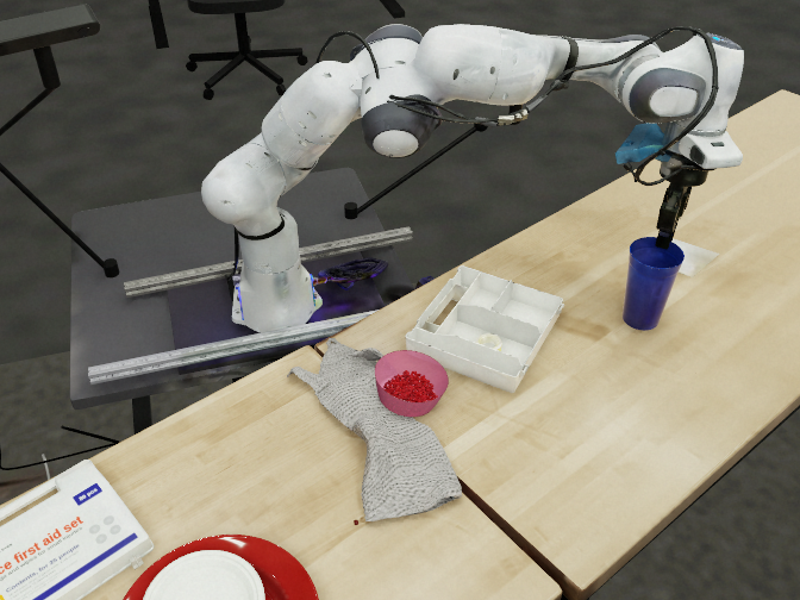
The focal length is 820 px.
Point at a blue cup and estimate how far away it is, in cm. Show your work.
Pixel: (647, 311)
Endpoints: (626, 281), (672, 286)
Apparent size = √((672 − 626)² + (286 − 281)²) = 46 px
Actual size ≈ 7.5 cm
Depth = focal length × actual size / apparent size = 820 × 7.5 / 46 = 133.7 cm
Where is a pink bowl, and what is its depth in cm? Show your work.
Pixel: (427, 366)
Endpoints: (376, 383), (448, 383)
Apparent size = 448 − 376 = 72 px
Actual size ≈ 11.8 cm
Depth = focal length × actual size / apparent size = 820 × 11.8 / 72 = 134.4 cm
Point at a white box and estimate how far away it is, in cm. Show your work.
Pixel: (489, 302)
Endpoints: (429, 304), (540, 347)
Apparent size = √((540 − 429)² + (347 − 304)²) = 119 px
Actual size ≈ 20.9 cm
Depth = focal length × actual size / apparent size = 820 × 20.9 / 119 = 144.0 cm
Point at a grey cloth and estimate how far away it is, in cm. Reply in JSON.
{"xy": [394, 468], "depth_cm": 118.6}
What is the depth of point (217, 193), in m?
1.376
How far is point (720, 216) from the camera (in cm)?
172.7
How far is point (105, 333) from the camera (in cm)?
169.7
